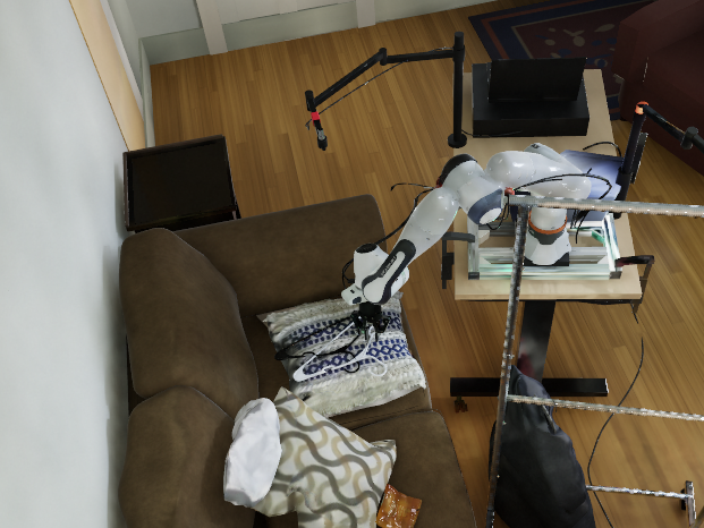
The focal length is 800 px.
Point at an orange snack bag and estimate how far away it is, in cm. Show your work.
Position in the image: (403, 510)
Edge pixels: (381, 505), (416, 518)
Apparent size = sqrt((416 - 381)^2 + (518 - 505)^2) = 37 px
Real size ≈ 12.1 cm
Distance from the camera = focal length * real size / apparent size = 800 * 12.1 / 37 = 261.6 cm
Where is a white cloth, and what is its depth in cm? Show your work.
Position in the image: (249, 460)
Edge pixels: (242, 505), (266, 399)
Apparent size = sqrt((266 - 242)^2 + (505 - 399)^2) = 109 px
Real size ≈ 32.9 cm
Distance from the camera = focal length * real size / apparent size = 800 * 32.9 / 109 = 241.5 cm
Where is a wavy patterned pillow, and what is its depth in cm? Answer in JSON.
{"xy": [328, 486], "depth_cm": 236.0}
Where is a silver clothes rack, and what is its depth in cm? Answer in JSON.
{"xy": [684, 500], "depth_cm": 291.2}
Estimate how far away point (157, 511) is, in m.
2.150
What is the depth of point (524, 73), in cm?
295.9
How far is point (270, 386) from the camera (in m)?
2.832
